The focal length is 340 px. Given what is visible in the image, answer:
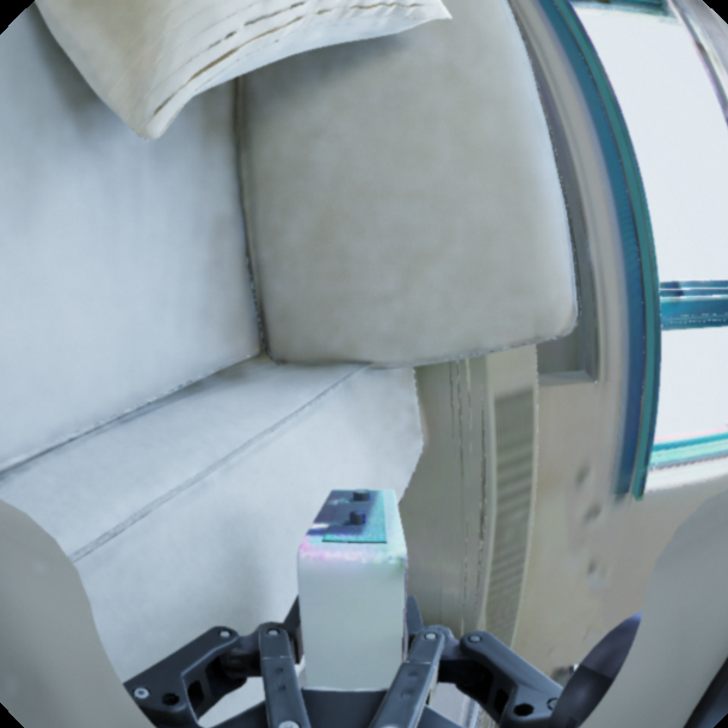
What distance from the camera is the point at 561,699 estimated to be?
14 mm

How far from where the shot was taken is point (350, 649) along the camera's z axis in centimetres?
10.8

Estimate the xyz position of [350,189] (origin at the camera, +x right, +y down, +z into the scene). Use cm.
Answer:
(-1.6, -20.2, 36.1)

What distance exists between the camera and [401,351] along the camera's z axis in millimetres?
423

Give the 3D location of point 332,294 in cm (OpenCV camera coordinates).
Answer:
(-3.7, -8.1, 39.0)

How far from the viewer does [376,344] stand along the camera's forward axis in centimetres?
41.3

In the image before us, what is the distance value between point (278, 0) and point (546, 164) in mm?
411

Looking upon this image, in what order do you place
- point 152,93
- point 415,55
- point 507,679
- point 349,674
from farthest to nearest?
point 415,55 → point 152,93 → point 349,674 → point 507,679

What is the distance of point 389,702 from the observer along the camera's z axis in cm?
6.3

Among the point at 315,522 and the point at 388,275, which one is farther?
the point at 388,275

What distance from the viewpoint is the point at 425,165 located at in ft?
1.17

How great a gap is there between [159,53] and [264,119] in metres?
0.27

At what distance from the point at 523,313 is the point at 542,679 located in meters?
0.42

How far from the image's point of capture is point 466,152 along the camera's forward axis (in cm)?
35.6

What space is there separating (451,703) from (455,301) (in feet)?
3.22

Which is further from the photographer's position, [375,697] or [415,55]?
[415,55]

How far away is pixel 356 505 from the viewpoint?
0.18 m
